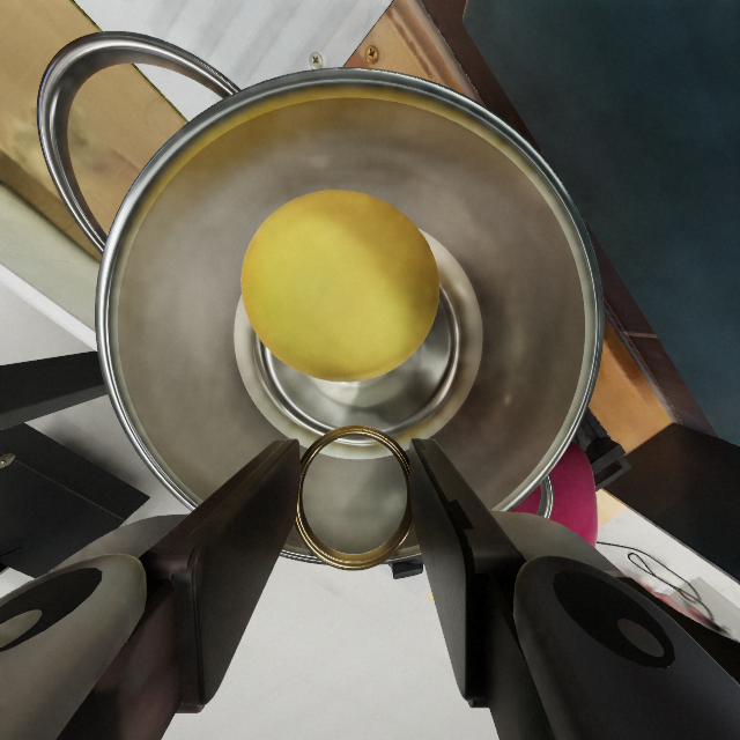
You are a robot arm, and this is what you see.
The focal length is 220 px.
Let's figure out how wide the yellow ball at (x=332, y=317) is. No need to be exact. -> 5 cm
Any idea how wide the brass metal ring at (x=347, y=563) is? No need to be exact. -> 3 cm
